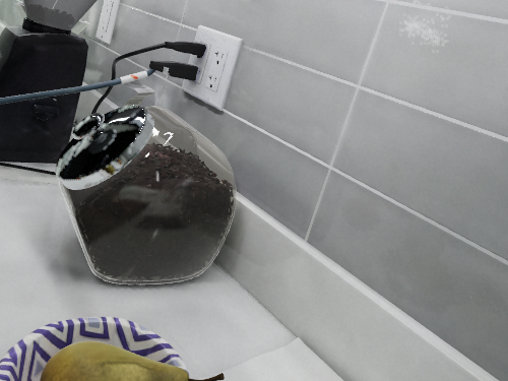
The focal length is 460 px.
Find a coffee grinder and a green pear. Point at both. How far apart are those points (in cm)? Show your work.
Coffee grinder: pixel (49, 49), depth: about 77.0 cm
Green pear: pixel (102, 371), depth: about 34.1 cm
Offset in the image plane: about 38.8 cm
Depth offset = 77.0 - 34.1 = 42.9 cm
Total distance = sqrt(offset in the image plane^2 + depth offset^2) = sqrt(38.8^2 + 42.9^2) = 57.8 cm
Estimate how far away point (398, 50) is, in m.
0.509
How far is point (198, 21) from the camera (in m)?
0.784
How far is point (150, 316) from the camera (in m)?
0.513
